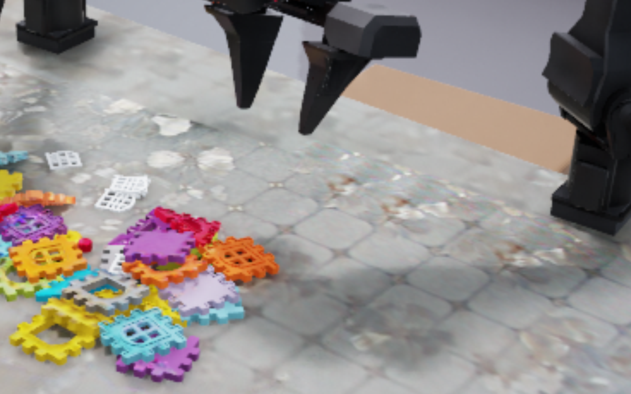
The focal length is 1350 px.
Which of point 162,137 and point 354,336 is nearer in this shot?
point 354,336

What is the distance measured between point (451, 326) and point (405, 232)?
140 mm

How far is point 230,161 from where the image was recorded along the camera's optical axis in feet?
4.068

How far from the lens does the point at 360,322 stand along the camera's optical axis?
102.3 cm

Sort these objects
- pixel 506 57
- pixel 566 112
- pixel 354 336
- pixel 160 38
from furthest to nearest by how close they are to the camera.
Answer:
1. pixel 506 57
2. pixel 160 38
3. pixel 566 112
4. pixel 354 336

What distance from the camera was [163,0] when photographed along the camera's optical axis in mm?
2842

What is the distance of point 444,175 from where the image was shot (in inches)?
48.76

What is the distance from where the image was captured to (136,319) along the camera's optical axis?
0.991 metres

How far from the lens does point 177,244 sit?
3.497ft

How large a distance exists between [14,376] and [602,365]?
1.392 ft

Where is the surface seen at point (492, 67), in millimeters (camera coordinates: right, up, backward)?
(340, 248, -2620)

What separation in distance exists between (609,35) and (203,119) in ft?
1.371

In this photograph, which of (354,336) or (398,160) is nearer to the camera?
(354,336)

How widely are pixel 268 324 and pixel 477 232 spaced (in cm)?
23.0

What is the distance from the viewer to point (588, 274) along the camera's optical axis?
1.102 meters

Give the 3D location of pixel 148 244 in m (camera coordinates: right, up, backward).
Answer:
(-0.133, -0.037, -1.067)

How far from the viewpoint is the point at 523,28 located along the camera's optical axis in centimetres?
280.5

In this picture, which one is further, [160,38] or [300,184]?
[160,38]

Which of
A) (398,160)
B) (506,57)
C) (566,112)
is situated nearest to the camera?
(566,112)

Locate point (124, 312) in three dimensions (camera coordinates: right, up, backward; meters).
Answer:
(-0.143, -0.087, -1.005)

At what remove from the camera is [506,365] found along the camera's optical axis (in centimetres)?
98.6

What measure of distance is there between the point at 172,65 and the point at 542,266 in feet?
1.633

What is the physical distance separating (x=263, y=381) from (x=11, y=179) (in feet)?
1.155
